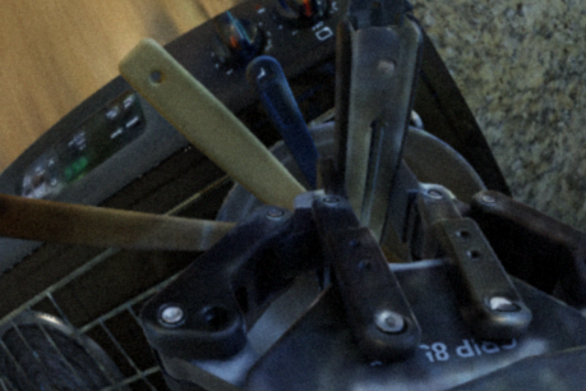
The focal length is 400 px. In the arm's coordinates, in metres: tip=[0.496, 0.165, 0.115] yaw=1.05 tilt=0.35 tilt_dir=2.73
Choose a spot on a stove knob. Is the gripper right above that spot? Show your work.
Stove knob: pixel (293, 4)
Spot straight below the gripper: (328, 154)
Offset right in the image ≈ -0.025 m
Offset up in the image ≈ 0.146 m
Image right, in the arm's axes = (cos(yaw), sin(yaw)) = (cos(1.05), sin(1.05)) = (0.498, 0.867)
Image up, in the arm's axes = (-sin(yaw), cos(yaw)) = (-0.867, 0.498)
Move = offset right * image right + offset up * image up = -0.025 * (0.498, 0.867) + 0.146 * (-0.867, 0.498) = (-0.139, 0.051) m
Goal = tip + move = (0.496, 0.165) + (-0.139, 0.051) = (0.357, 0.216) m
Distance to move = sqrt((-0.139)^2 + 0.051^2) = 0.148 m
Lined up (within 0.02 m)? 0.148 >= 0.02, so no
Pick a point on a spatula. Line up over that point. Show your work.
Spatula: pixel (293, 128)
Spot straight below the gripper: (328, 154)
Offset right in the image ≈ -0.029 m
Offset up in the image ≈ 0.022 m
Image right, in the arm's axes = (cos(yaw), sin(yaw)) = (cos(1.05), sin(1.05)) = (0.498, 0.867)
Image up, in the arm's axes = (-sin(yaw), cos(yaw)) = (-0.867, 0.498)
Move = offset right * image right + offset up * image up = -0.029 * (0.498, 0.867) + 0.022 * (-0.867, 0.498) = (-0.034, -0.014) m
Goal = tip + move = (0.496, 0.165) + (-0.034, -0.014) = (0.462, 0.151) m
Distance to move = sqrt((-0.034)^2 + (-0.014)^2) = 0.037 m
Lined up before the move (within 0.02 m)? 0.037 >= 0.02, so no
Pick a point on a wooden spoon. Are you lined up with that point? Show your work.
Wooden spoon: pixel (166, 96)
Spot straight below the gripper: (328, 154)
Offset right in the image ≈ -0.090 m
Offset up in the image ≈ 0.040 m
Image right, in the arm's axes = (cos(yaw), sin(yaw)) = (cos(1.05), sin(1.05)) = (0.498, 0.867)
Image up, in the arm's axes = (-sin(yaw), cos(yaw)) = (-0.867, 0.498)
Move = offset right * image right + offset up * image up = -0.090 * (0.498, 0.867) + 0.040 * (-0.867, 0.498) = (-0.080, -0.058) m
Goal = tip + move = (0.496, 0.165) + (-0.080, -0.058) = (0.416, 0.107) m
Distance to move = sqrt((-0.080)^2 + (-0.058)^2) = 0.099 m
Lined up (within 0.02 m)? 0.099 >= 0.02, so no
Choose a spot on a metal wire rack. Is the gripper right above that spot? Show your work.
Metal wire rack: pixel (47, 293)
Spot straight below the gripper: (328, 154)
Offset right in the image ≈ -0.311 m
Offset up in the image ≈ -0.145 m
Image right, in the arm's axes = (cos(yaw), sin(yaw)) = (cos(1.05), sin(1.05)) = (0.498, 0.867)
Image up, in the arm's axes = (-sin(yaw), cos(yaw)) = (-0.867, 0.498)
Move = offset right * image right + offset up * image up = -0.311 * (0.498, 0.867) + (-0.145) * (-0.867, 0.498) = (-0.029, -0.342) m
Goal = tip + move = (0.496, 0.165) + (-0.029, -0.342) = (0.467, -0.177) m
Distance to move = sqrt((-0.029)^2 + (-0.342)^2) = 0.343 m
Lined up (within 0.02 m)? 0.343 >= 0.02, so no
